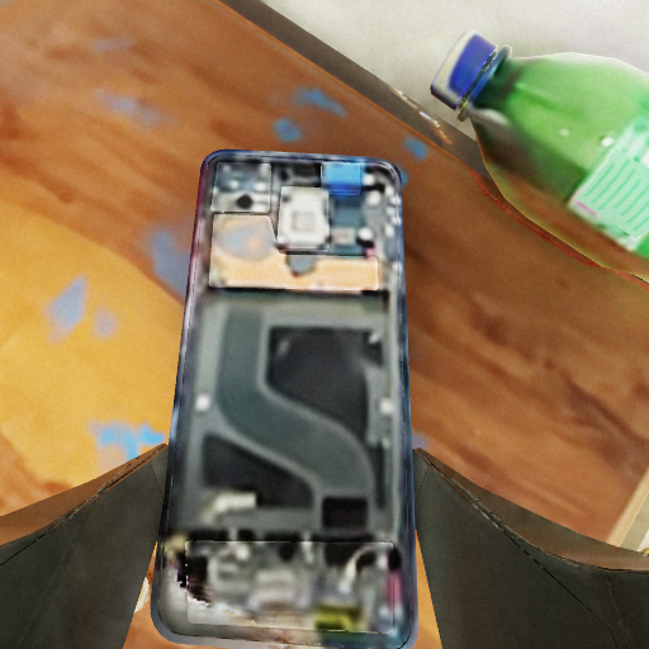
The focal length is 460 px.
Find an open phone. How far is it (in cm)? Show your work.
Location: (321, 465)
Edge pixels: (173, 399), (409, 399)
Size in pixels = 409 - 173 = 236 px
Physical size ≈ 7.3 cm
Distance from the camera = focal length · physical size / size in pixels = 460 · 7.3 / 236 = 14.2 cm
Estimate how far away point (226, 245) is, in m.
0.159
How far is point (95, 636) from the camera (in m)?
0.096
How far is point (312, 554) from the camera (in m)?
0.130
